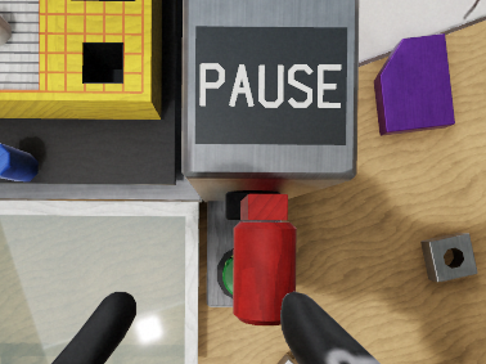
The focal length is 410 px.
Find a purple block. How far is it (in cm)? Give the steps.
Location: (404, 100)
Edges: (406, 37), (417, 130)
Size in pixels = √((417 − 406)² + (130 − 37)²) = 94 px
Physical size ≈ 6.1 cm
Depth = focal length × physical size / size in pixels = 410 × 6.1 / 94 = 26.6 cm
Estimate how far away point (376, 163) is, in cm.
27.8
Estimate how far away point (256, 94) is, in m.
0.118
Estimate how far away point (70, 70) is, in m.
0.195
